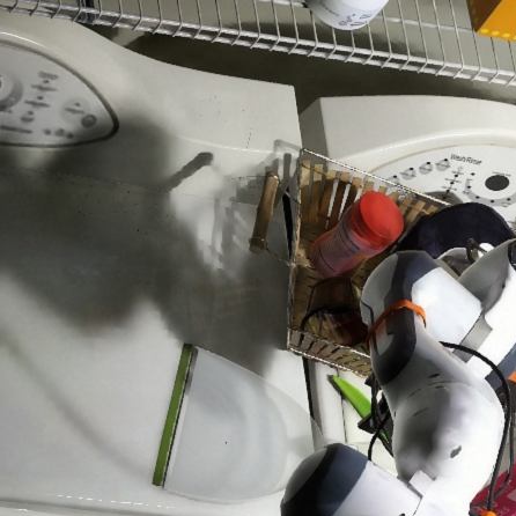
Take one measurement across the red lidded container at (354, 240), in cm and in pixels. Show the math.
Real size ≈ 13.2 cm
Opposite edges: (320, 275), (393, 202)
Size in the image = √((393 − 320)² + (275 − 202)²) = 103 px
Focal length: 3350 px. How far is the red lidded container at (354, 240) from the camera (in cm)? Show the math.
Distance = focal length × real size ÷ size in the image = 3350 × 13.2 ÷ 103 = 429.3 cm
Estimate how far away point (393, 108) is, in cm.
417.5
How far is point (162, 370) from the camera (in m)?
3.958
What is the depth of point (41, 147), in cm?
396.6
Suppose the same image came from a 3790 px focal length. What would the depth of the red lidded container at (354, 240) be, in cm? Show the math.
Distance = focal length × real size ÷ size in the image = 3790 × 13.2 ÷ 103 = 485.7 cm
